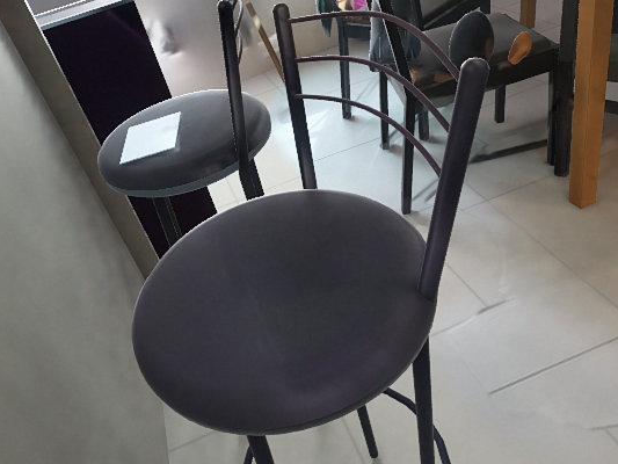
### Work out which of the white paper at pixel [162, 131] and the spot at [87, 87] is closer to the camera. Answer in a sentence.
Of the two, the white paper at pixel [162, 131] and the spot at [87, 87], the one nearest the camera is the white paper at pixel [162, 131].

### More than 200cm between the camera and the dining table at pixel [595, 45]? (Y/N)
N

### Estimate, in the real 3D scene, the distance from the white paper at pixel [162, 131] to the dining table at pixel [595, 45]. Answer in a sentence.
The direct distance between the white paper at pixel [162, 131] and the dining table at pixel [595, 45] works out to 111.9cm.

### What's the range from the camera to the bar stool at pixel [355, 294]? Answer in a sentence.
The bar stool at pixel [355, 294] sits 50.5cm from the camera.

### For this image, determine the depth of the spot at [397, 9]. Answer in a sentence.
From the viewpoint of this photo, the spot at [397, 9] is 150.4cm away.

### How far away from the viewer does the spot at [333, 15] sit? Answer in a sentence.
The spot at [333, 15] sits 54.4cm from the camera.

### For this image, determine the depth of the spot at [44, 20]. Answer in a sentence.
The distance between the camera and the spot at [44, 20] comes out to 140.7cm.

### Say the depth of the spot at [299, 87]. Answer in a sentence.
Measured from the camera, the spot at [299, 87] is 63.2cm away.

